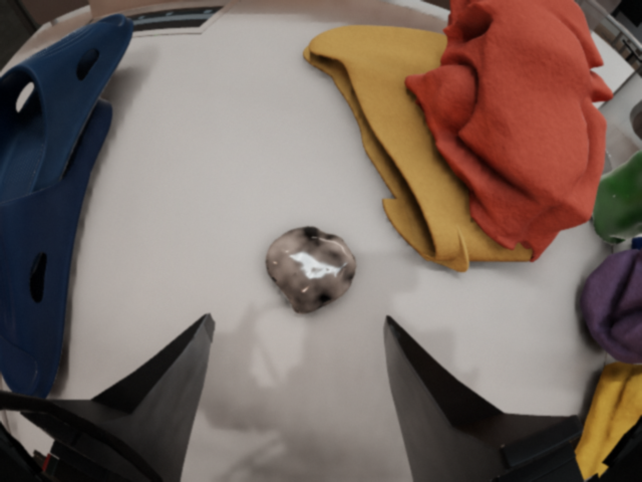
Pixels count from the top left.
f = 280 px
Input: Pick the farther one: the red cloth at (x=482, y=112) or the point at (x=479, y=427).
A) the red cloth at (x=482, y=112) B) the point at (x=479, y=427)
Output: A
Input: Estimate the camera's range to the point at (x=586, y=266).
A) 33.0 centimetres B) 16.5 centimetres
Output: B
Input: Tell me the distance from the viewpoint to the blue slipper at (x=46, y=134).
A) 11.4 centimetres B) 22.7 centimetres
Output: A
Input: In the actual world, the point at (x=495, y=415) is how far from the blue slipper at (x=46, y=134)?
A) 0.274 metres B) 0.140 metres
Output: A
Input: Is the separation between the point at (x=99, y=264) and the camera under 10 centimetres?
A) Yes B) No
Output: B
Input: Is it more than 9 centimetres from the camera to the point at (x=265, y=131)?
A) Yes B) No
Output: A
